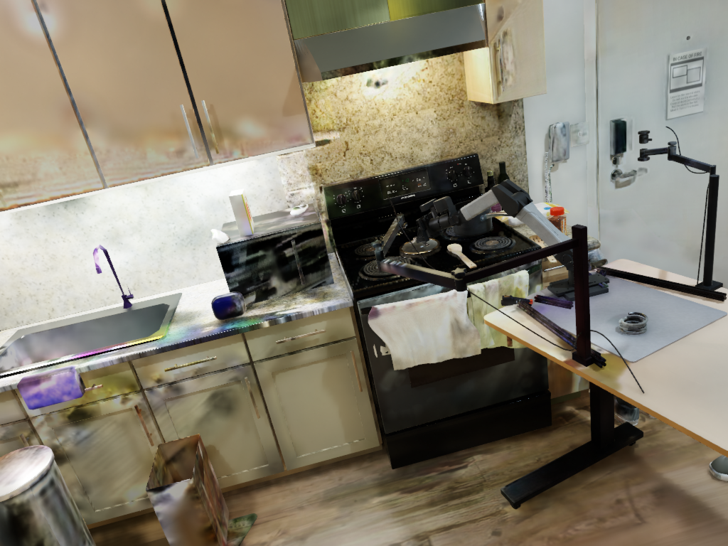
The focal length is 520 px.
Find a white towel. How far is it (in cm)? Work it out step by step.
Position in the image: (425, 333)
Edge pixels: (381, 339), (470, 321)
Span in pixels = √((470 - 381)² + (339 - 321)²) = 91 px
Physical span ≈ 34.6 cm
Depth = focal length · physical span / span in pixels = 520 · 34.6 / 91 = 197.7 cm
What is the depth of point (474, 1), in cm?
201.0
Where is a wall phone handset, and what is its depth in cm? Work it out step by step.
Position in the image: (561, 132)
Edge pixels: (559, 122), (559, 162)
Span in pixels = 162 - 122 = 40 px
Physical span ≈ 19.5 cm
Depth = focal length · physical span / span in pixels = 520 · 19.5 / 40 = 253.5 cm
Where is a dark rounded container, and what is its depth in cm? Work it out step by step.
Position in the image: (237, 305)
Edge pixels: (212, 309), (244, 301)
Span in pixels = √((244 - 212)² + (309 - 301)²) = 33 px
Physical span ≈ 12.7 cm
Depth = focal length · physical span / span in pixels = 520 · 12.7 / 33 = 200.1 cm
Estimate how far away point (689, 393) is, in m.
1.25
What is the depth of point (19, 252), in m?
2.34
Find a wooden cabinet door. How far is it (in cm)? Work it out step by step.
Position in the image: (505, 55)
Edge pixels: (487, 52), (545, 47)
Span in pixels = √((545 - 487)² + (52 - 47)²) = 58 px
Physical span ≈ 24.4 cm
Depth = focal length · physical span / span in pixels = 520 · 24.4 / 58 = 218.8 cm
